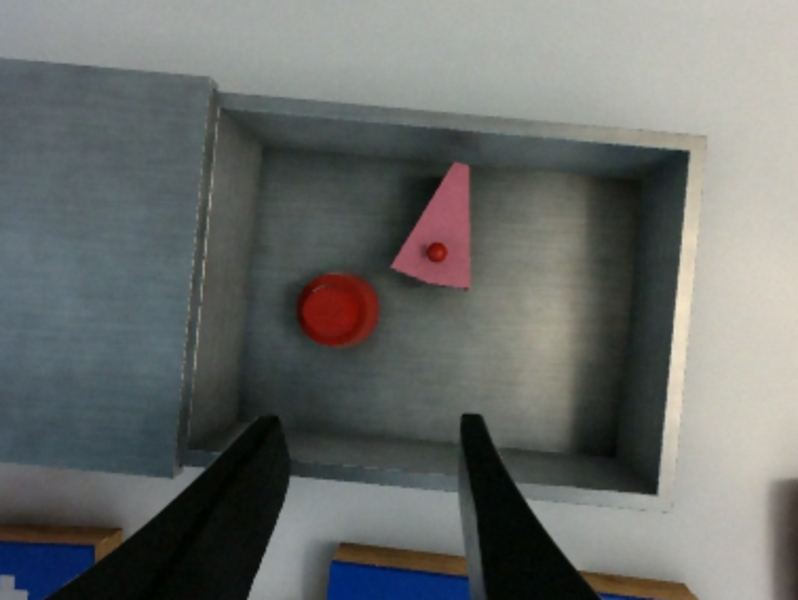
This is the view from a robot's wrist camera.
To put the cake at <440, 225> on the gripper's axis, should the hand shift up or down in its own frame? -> up
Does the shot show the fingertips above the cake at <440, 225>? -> no
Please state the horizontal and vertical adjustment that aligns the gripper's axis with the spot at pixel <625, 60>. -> right 0.10 m, up 0.09 m
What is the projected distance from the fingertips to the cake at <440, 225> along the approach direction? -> about 0.08 m
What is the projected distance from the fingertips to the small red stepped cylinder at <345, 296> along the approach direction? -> about 0.06 m
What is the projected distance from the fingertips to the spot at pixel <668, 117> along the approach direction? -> about 0.13 m
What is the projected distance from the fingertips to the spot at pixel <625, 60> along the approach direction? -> about 0.14 m
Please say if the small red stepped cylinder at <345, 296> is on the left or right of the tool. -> left
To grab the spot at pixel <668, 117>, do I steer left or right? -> right
